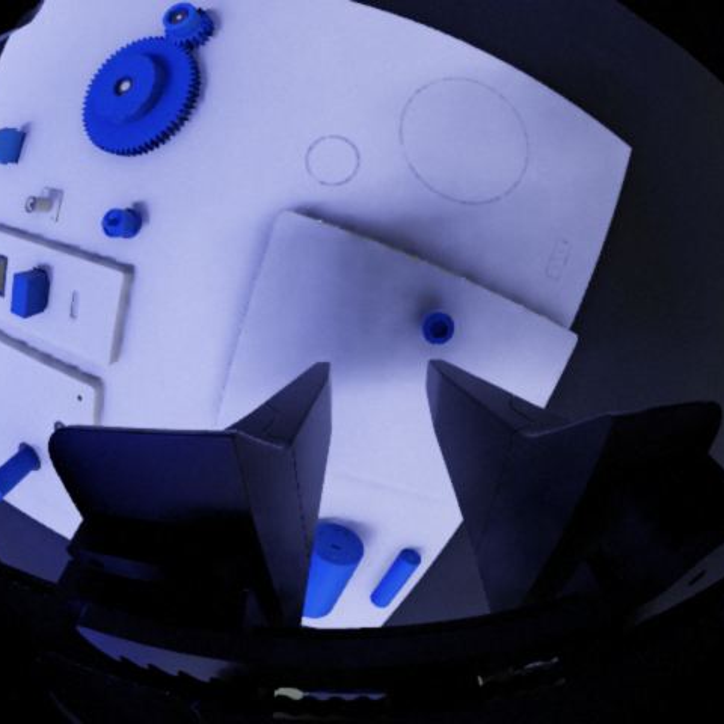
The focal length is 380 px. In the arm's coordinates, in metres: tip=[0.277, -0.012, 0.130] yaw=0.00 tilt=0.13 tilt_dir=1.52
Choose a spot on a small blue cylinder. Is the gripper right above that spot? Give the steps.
Small blue cylinder: at (438, 322)
Going straight down, the gripper lands at: (368, 337)
Gap right in the picture: about 0.028 m
Gap up in the picture: about 0.008 m
Picture right, in the arm's axes = (cos(yaw), sin(yaw)) = (cos(0.00), sin(0.00)) = (1.000, 0.000)
Picture up, in the arm's axes = (-sin(yaw), cos(yaw)) = (0.000, 1.000)
Move = gap right * picture right + gap up * picture up = 0.028 * (1.000, 0.000) + 0.008 * (0.000, 1.000) = (0.028, 0.008) m
New position = tip + move = (0.277, -0.012) + (0.028, 0.008) = (0.305, -0.004) m
Distance to move = sqrt(0.028^2 + 0.008^2) = 0.029 m
Lined up (within 0.02 m)? 0.029 >= 0.02, so no
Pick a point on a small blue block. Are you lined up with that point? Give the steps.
Small blue block: at (0, 150)
Going straight down, the gripper lands at: (368, 337)
Gap right in the picture: about -0.190 m
Gap up in the picture: about 0.114 m
Picture right, in the arm's axes = (cos(yaw), sin(yaw)) = (cos(0.00), sin(0.00)) = (1.000, 0.000)
Picture up, in the arm's axes = (-sin(yaw), cos(yaw)) = (0.000, 1.000)
Move = gap right * picture right + gap up * picture up = -0.190 * (1.000, 0.000) + 0.114 * (0.000, 1.000) = (-0.190, 0.114) m
New position = tip + move = (0.277, -0.012) + (-0.190, 0.114) = (0.087, 0.102) m
Distance to move = sqrt((-0.190)^2 + 0.114^2) = 0.222 m
Lined up (within 0.02 m)? 0.222 >= 0.02, so no
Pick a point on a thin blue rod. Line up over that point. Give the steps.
Thin blue rod: at (383, 596)
Going straight down, the gripper lands at: (368, 337)
Gap right in the picture: about 0.012 m
Gap up in the picture: about -0.173 m
Picture right, in the arm's axes = (cos(yaw), sin(yaw)) = (cos(0.00), sin(0.00)) = (1.000, 0.000)
Picture up, in the arm's axes = (-sin(yaw), cos(yaw)) = (0.000, 1.000)
Move = gap right * picture right + gap up * picture up = 0.012 * (1.000, 0.000) + (-0.173) * (0.000, 1.000) = (0.012, -0.173) m
New position = tip + move = (0.277, -0.012) + (0.012, -0.173) = (0.289, -0.185) m
Distance to move = sqrt(0.012^2 + (-0.173)^2) = 0.173 m
Already lined up (within 0.02 m)? 0.173 >= 0.02, so no
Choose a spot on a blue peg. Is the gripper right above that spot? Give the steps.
Blue peg: at (5, 478)
Going straight down, the gripper lands at: (368, 337)
Gap right in the picture: about -0.216 m
Gap up in the picture: about -0.070 m
Picture right, in the arm's axes = (cos(yaw), sin(yaw)) = (cos(0.00), sin(0.00)) = (1.000, 0.000)
Picture up, in the arm's axes = (-sin(yaw), cos(yaw)) = (0.000, 1.000)
Move = gap right * picture right + gap up * picture up = -0.216 * (1.000, 0.000) + (-0.070) * (0.000, 1.000) = (-0.216, -0.070) m
New position = tip + move = (0.277, -0.012) + (-0.216, -0.070) = (0.061, -0.082) m
Distance to move = sqrt((-0.216)^2 + (-0.070)^2) = 0.227 m
Lined up (within 0.02 m)? 0.227 >= 0.02, so no
